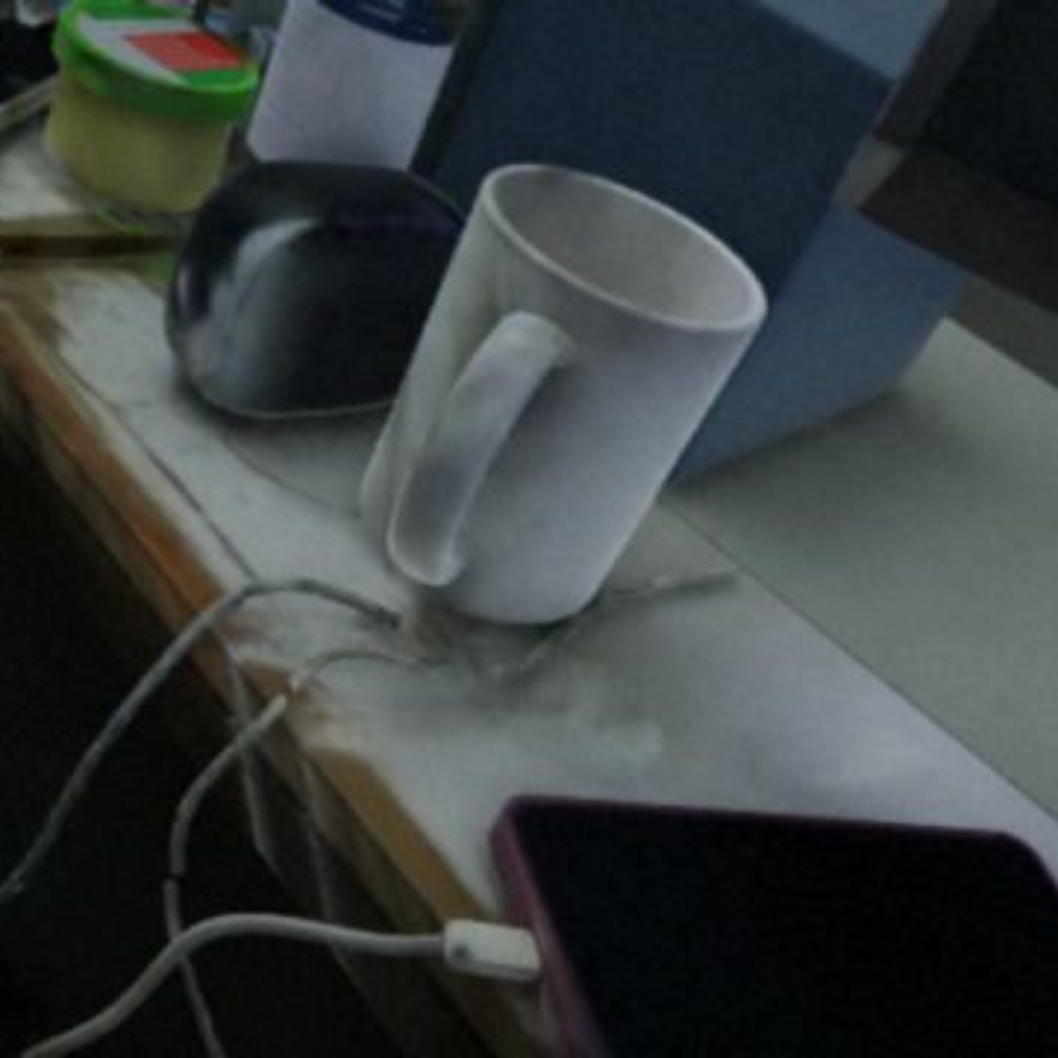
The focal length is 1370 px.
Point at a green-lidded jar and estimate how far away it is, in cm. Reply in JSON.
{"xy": [107, 154], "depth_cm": 46.9}
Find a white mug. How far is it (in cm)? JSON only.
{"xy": [465, 480], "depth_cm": 31.3}
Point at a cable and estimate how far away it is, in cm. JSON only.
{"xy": [1, 900], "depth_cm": 35.8}
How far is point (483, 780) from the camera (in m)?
0.336
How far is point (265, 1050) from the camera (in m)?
0.589
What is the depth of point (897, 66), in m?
0.404
